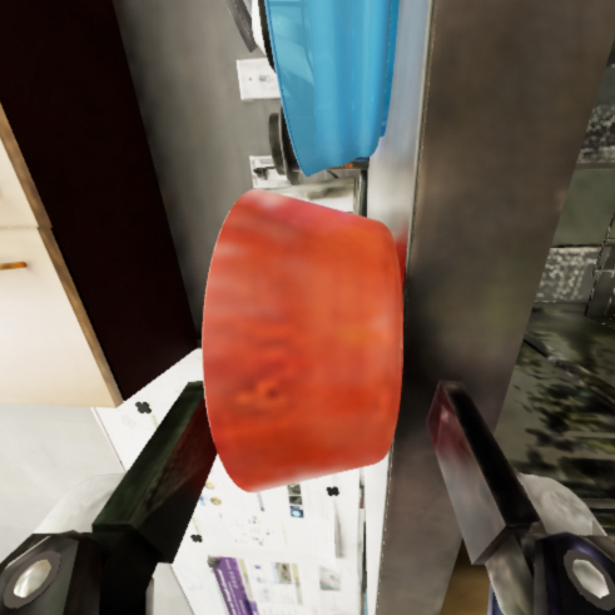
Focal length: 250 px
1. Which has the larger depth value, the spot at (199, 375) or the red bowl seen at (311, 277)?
spot at (199, 375)
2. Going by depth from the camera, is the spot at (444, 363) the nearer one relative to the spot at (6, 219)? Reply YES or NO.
YES.
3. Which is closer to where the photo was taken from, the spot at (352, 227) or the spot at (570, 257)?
spot at (352, 227)
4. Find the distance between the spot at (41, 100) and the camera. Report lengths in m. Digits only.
0.498
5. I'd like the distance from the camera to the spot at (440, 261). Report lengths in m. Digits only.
0.071
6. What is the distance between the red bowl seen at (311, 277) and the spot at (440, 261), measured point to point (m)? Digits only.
0.038
